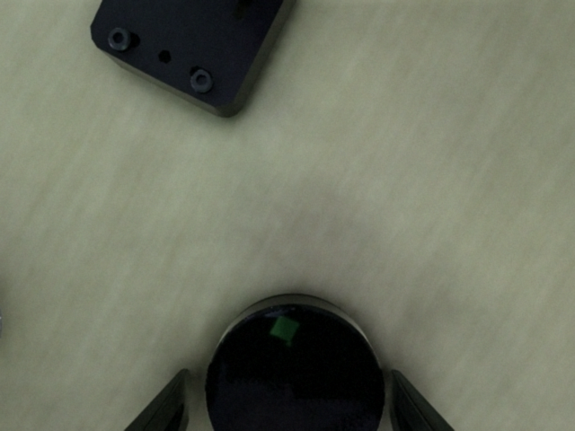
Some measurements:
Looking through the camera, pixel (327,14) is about 97 millimetres away.
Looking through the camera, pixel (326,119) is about 98 millimetres away.
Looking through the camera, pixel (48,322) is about 103 millimetres away.
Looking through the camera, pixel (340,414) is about 89 millimetres away.
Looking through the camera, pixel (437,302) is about 100 millimetres away.
